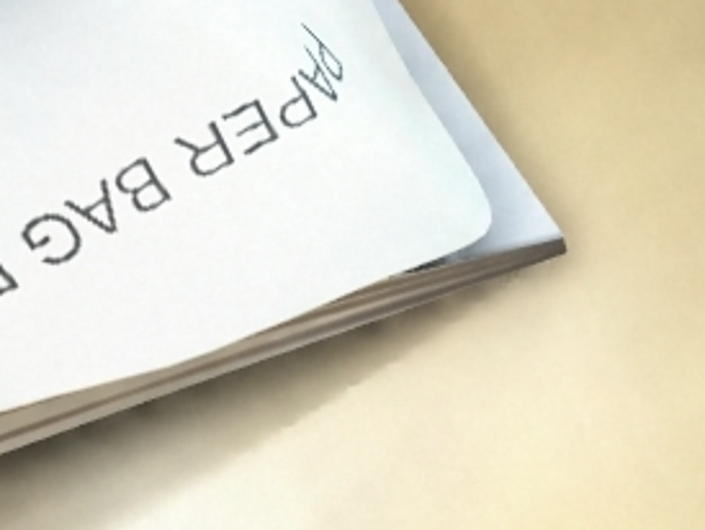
sensor-to-pixel column 688, row 466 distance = 48.2 cm
lens-to-paper bag located at column 219, row 168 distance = 47.0 cm
camera-to-pixel column 127, row 73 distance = 45.5 cm
Distance (pixel column 459, row 9, the paper bag located at column 219, row 168) = 10.7 cm
distance from camera to pixel column 600, row 397 = 49.5 cm
